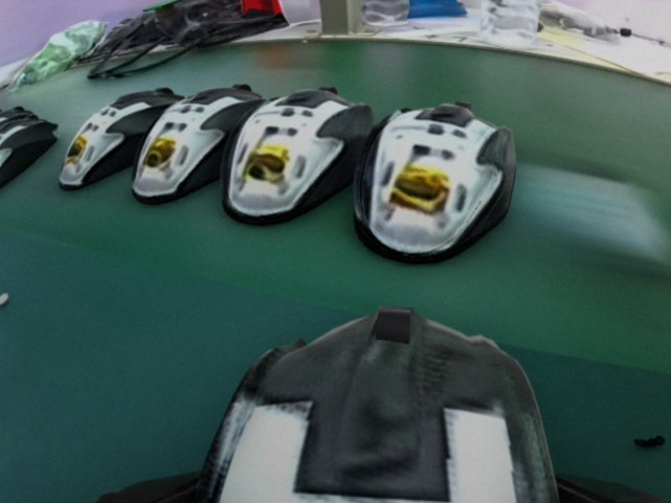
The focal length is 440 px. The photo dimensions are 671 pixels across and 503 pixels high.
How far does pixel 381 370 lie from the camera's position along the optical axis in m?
0.077

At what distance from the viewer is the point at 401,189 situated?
0.174m

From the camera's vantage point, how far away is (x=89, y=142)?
0.263 m

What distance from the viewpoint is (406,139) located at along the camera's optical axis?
18.6 centimetres

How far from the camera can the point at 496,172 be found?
0.590ft

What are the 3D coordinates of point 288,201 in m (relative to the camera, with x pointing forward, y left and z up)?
(0.202, 0.022, 0.023)

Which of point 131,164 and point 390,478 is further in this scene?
point 131,164

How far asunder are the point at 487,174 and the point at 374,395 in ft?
0.437

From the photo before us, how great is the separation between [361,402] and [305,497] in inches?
0.74

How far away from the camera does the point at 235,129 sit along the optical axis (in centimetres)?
23.1

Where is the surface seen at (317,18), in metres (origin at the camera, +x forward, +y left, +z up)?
(0.605, 0.037, 0.357)

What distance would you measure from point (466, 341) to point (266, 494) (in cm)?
6.4

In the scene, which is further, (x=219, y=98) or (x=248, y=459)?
(x=219, y=98)

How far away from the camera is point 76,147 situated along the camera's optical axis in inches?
10.39

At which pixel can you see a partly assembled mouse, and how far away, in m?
[417, 200], 0.170 m

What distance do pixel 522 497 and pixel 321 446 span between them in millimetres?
35

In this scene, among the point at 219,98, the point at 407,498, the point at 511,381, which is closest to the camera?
the point at 407,498

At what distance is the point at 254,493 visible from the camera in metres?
0.064
